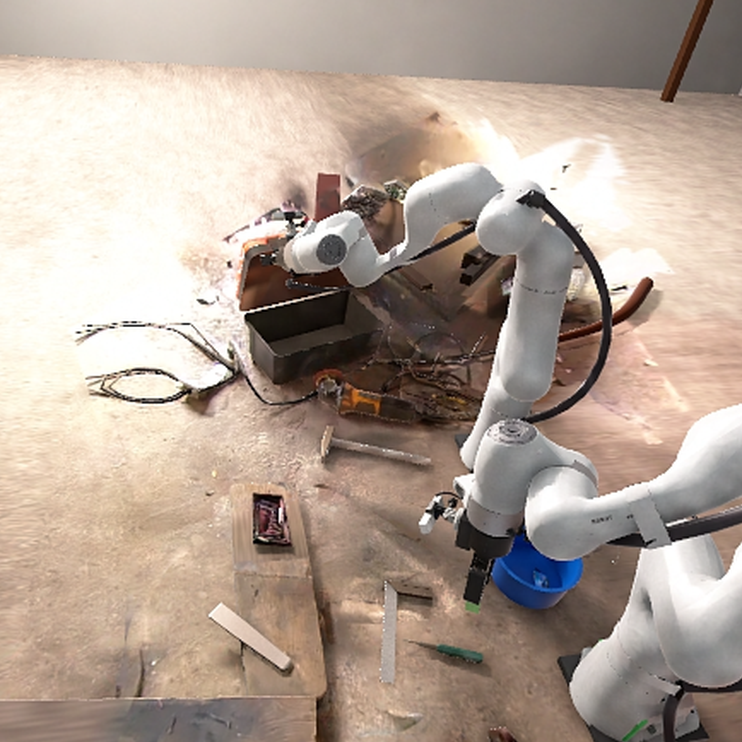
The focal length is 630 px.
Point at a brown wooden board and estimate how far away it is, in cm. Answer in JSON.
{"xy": [277, 595], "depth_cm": 122.9}
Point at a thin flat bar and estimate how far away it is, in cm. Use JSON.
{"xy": [264, 648], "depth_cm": 113.7}
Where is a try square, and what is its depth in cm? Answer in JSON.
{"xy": [388, 618], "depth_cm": 124.9}
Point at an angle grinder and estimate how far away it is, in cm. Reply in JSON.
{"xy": [402, 409], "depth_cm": 168.5}
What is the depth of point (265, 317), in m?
1.900
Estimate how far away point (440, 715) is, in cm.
111.4
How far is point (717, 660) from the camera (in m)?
0.839
